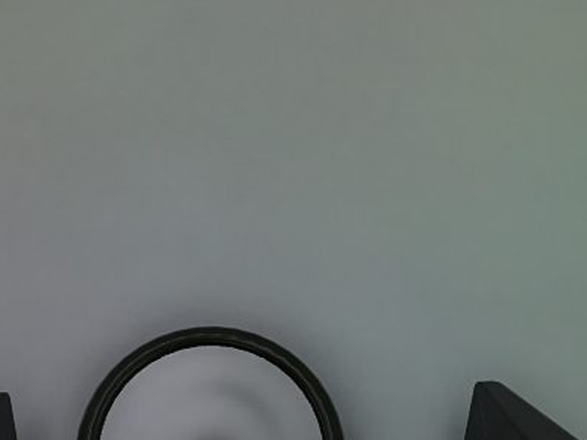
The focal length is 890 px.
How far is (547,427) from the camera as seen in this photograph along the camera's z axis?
0.312 ft

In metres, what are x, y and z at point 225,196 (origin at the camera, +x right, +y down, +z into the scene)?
(-0.011, -0.004, 0.148)

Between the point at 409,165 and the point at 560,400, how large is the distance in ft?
0.149

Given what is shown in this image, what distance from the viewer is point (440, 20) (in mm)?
169

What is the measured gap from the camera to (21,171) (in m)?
0.148

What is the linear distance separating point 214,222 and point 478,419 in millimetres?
56

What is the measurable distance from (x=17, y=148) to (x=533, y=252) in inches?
3.47

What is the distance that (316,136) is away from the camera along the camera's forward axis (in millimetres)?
155

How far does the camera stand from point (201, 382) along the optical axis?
116 millimetres

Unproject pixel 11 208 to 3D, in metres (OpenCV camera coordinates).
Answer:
(-0.047, -0.002, 0.144)

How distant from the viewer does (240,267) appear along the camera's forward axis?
0.466 feet

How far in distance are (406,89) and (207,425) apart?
0.248ft

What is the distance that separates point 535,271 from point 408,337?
0.080 feet

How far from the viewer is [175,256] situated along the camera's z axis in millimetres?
142

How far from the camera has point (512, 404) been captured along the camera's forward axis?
3.99 inches

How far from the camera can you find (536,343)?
0.139 metres

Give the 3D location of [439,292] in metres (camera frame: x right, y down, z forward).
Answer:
(0.023, 0.012, 0.142)

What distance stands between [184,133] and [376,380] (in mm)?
54
